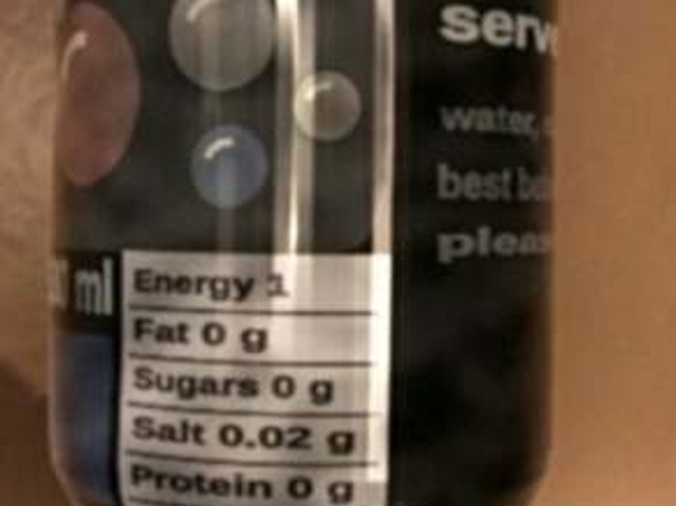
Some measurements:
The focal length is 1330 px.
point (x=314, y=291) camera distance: 14.3 cm
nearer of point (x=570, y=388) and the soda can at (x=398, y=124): the soda can at (x=398, y=124)
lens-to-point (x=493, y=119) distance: 15.1 cm
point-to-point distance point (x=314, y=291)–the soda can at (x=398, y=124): 2.0 cm
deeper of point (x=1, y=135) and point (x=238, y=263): point (x=1, y=135)
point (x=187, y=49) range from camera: 14.5 cm
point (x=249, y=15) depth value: 14.3 cm
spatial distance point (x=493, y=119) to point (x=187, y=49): 3.5 cm
